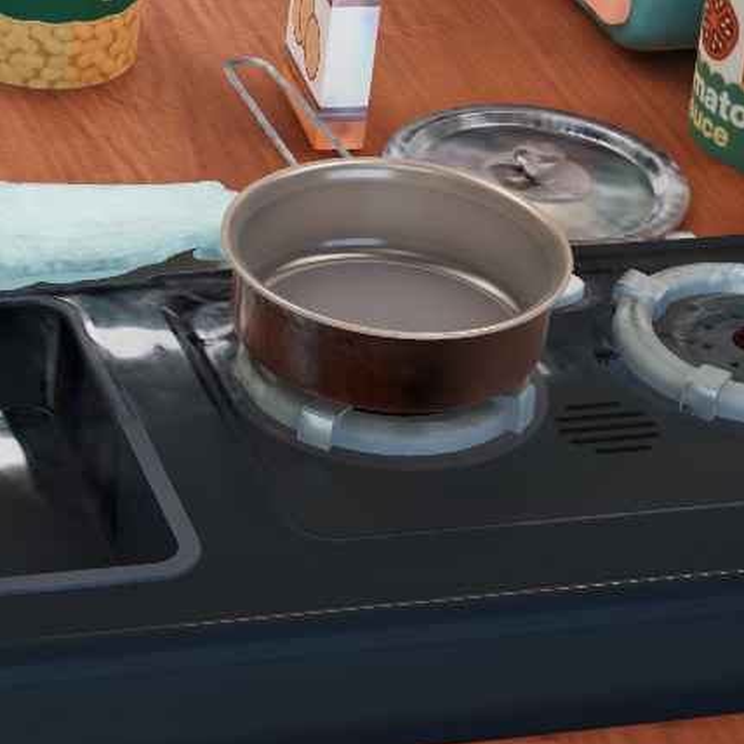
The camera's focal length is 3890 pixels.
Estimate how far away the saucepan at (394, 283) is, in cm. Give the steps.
Physical size ~ 9.6 cm
Endpoints: (234, 200), (538, 359)
Size in the image = sqrt((538 - 234)**2 + (359 - 200)**2) = 343 px
Distance = focal length * physical size / size in the image = 3890 * 9.6 / 343 = 108.9 cm
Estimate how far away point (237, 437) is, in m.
1.05
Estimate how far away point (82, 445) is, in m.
1.08
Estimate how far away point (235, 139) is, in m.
1.29
